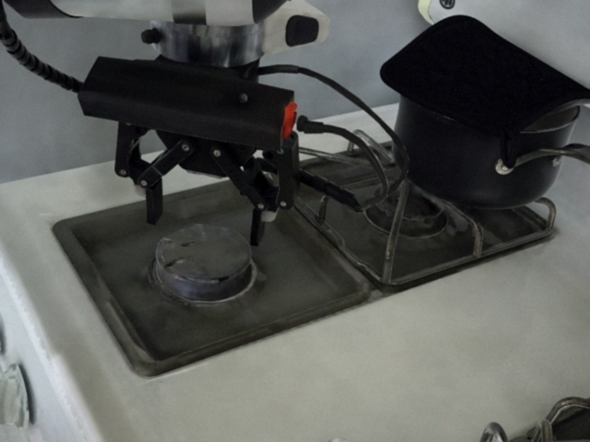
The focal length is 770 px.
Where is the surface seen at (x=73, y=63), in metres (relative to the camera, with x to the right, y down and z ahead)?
(-0.217, -0.154, 0.757)

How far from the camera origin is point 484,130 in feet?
2.11

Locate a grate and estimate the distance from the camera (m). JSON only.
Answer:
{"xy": [474, 224], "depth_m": 0.709}

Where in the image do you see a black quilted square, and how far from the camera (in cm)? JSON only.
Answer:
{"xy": [447, 63], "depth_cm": 74.3}

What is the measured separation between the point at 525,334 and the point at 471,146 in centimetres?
16.9

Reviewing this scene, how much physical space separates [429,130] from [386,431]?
28.3cm

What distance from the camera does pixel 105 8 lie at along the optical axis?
1.427 feet

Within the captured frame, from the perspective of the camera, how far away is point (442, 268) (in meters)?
0.70

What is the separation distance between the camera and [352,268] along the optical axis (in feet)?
2.27

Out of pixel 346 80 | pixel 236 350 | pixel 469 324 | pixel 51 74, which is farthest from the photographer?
pixel 346 80

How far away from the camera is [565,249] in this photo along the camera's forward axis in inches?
29.44

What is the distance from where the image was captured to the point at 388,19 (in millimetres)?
939

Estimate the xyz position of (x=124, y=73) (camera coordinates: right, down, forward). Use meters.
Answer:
(-0.113, -0.098, 0.514)

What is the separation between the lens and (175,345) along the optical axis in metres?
0.62

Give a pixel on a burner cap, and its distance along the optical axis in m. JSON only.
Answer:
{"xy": [203, 251], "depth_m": 0.683}

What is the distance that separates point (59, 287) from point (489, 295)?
1.199ft

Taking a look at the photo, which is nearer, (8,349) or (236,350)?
(236,350)

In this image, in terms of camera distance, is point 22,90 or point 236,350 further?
point 22,90

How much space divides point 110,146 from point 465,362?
44.1cm

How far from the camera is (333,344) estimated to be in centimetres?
61.1
